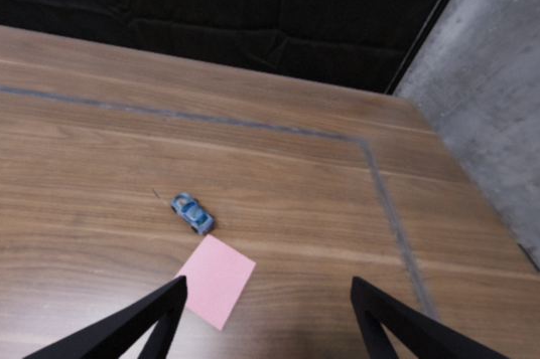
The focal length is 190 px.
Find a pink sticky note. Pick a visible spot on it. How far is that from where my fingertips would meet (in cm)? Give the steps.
Where the fingertips would meet: pixel (268, 286), depth: about 10.2 cm
Pink sticky note: pixel (215, 288), depth: about 22.0 cm
Forward = object depth - fingertip depth = 22.0 - 10.2 = 11.8 cm
Right of the fingertips: about -6.1 cm
Down from the fingertips: about 7.0 cm
Total distance = sqrt(forward^2 + right^2 + down^2) = sqrt(11.8^2 + (-6.1)^2 + 7.0^2) = 15.0 cm
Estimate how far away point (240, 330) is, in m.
0.201
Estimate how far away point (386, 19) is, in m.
0.488
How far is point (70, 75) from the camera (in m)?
0.423
